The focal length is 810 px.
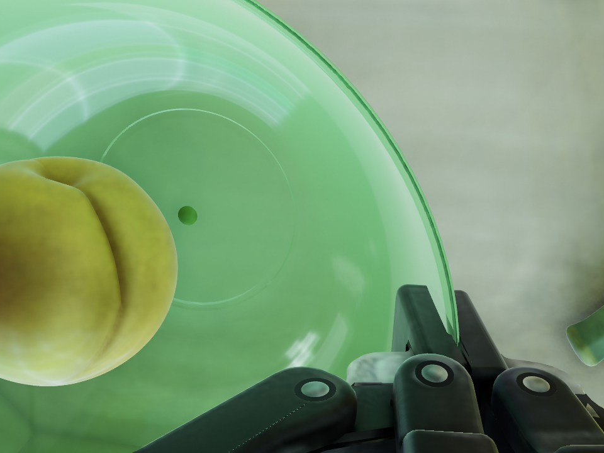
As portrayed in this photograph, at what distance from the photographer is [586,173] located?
0.22 metres

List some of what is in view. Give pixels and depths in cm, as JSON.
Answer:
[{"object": "fruit", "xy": [67, 297], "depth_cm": 18.4}]

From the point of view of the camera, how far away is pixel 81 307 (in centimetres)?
18.6

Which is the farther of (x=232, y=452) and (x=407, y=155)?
(x=407, y=155)

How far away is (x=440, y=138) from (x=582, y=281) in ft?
0.19

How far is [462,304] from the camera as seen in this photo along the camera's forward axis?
15.8cm

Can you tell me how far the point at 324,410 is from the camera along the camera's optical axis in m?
0.11

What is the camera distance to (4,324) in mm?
182

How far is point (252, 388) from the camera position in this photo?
0.386ft

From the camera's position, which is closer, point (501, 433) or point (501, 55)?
point (501, 433)

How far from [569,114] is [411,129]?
1.62 inches

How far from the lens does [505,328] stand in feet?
0.77

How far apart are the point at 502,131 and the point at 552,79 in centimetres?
1.8

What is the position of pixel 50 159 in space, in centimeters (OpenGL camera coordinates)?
(-6.6, 1.8, -21.1)

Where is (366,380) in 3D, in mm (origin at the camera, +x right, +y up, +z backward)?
(11, -25, -133)

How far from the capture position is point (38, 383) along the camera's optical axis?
0.661 ft

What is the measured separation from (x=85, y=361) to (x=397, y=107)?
4.13 inches

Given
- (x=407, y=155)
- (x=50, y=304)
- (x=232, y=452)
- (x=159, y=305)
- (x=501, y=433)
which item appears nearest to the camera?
(x=232, y=452)
